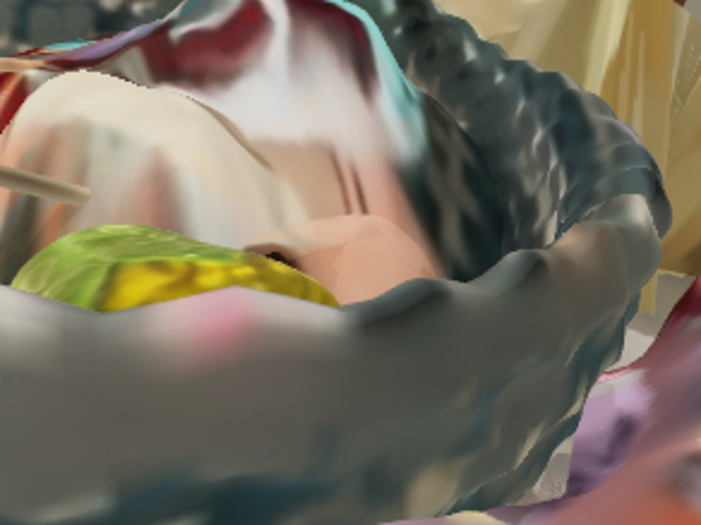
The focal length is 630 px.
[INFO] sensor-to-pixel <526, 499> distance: 14 cm
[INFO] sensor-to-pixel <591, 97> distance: 13 cm
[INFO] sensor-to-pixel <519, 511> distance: 6 cm
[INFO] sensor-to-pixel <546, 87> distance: 15 cm
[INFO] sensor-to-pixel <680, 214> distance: 25 cm
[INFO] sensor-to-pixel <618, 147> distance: 11 cm
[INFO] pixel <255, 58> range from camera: 16 cm
